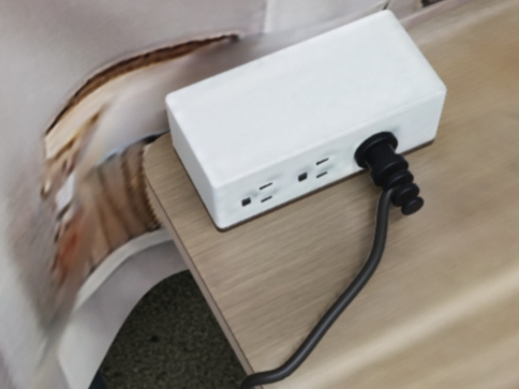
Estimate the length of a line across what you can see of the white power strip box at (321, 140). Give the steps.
Physical span ≈ 14.0 cm
Endpoints: (195, 190), (445, 93)
Span in pixels = √((445 − 195)² + (190 − 93)²) = 268 px
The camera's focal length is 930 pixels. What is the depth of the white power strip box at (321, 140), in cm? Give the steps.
Distance = focal length × physical span / span in pixels = 930 × 14.0 / 268 = 48.6 cm
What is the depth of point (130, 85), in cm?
49.4
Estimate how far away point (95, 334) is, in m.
0.631
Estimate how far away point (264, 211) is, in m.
0.504
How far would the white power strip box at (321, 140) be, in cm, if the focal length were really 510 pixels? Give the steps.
Distance = focal length × physical span / span in pixels = 510 × 14.0 / 268 = 26.6 cm
